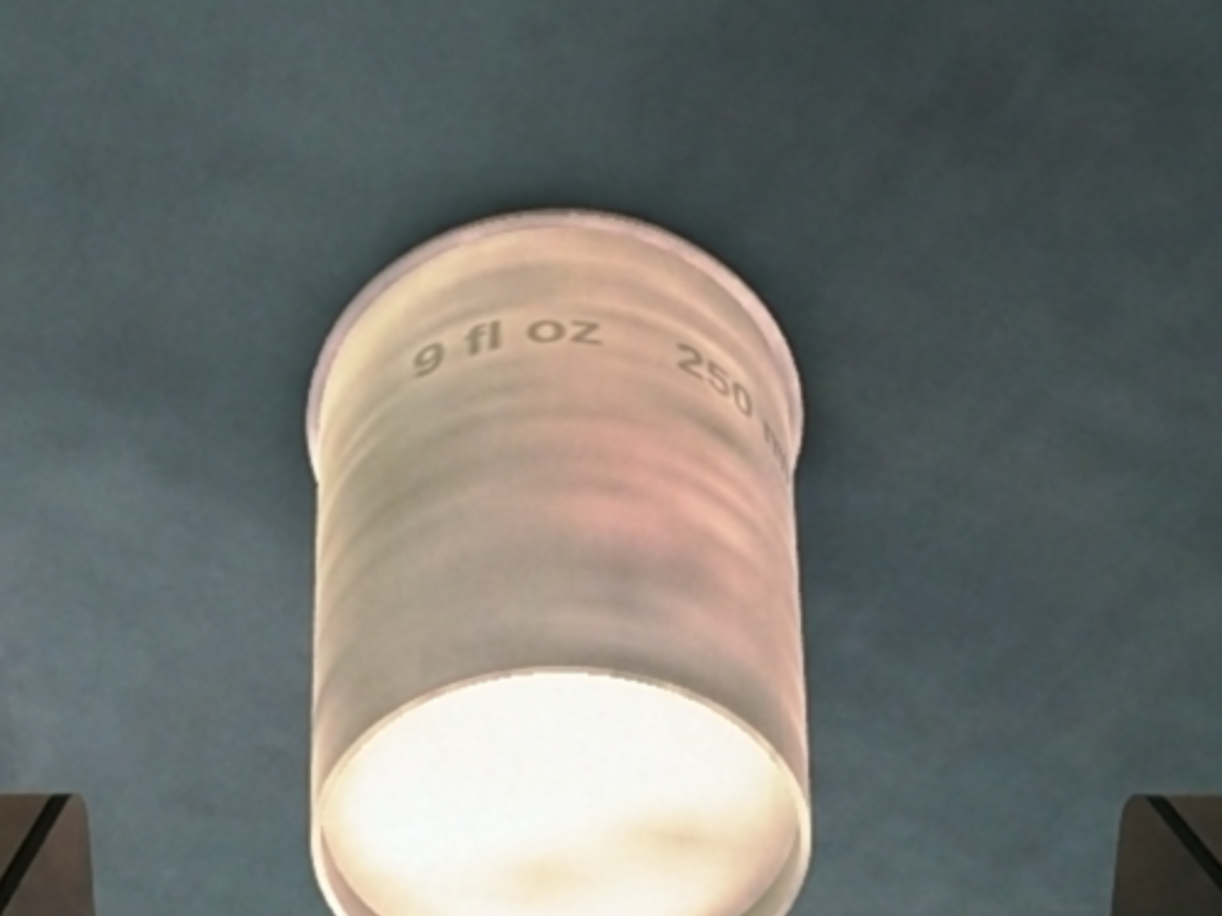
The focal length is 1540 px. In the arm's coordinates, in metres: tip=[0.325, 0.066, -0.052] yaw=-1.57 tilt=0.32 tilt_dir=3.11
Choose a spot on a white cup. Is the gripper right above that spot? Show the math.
White cup: at (562, 491)
Spot straight below the gripper: (590, 656)
Gap right in the picture ~ -0.002 m
Gap up in the picture ~ 0.006 m
Picture right, in the arm's axes = (cos(yaw), sin(yaw)) = (cos(-1.57), sin(-1.57)) = (0.001, -1.000)
Picture up, in the arm's axes = (-sin(yaw), cos(yaw)) = (1.000, 0.001)
Move = gap right * picture right + gap up * picture up = -0.002 * (0.001, -1.000) + 0.006 * (1.000, 0.001) = (0.006, 0.002) m
New position = tip + move = (0.325, 0.066) + (0.006, 0.002) = (0.331, 0.068) m
Distance to move = sqrt(0.006**2 + 0.002**2) = 0.006 m
Lined up (within 0.02 m)? 0.006 < 0.02, so yes
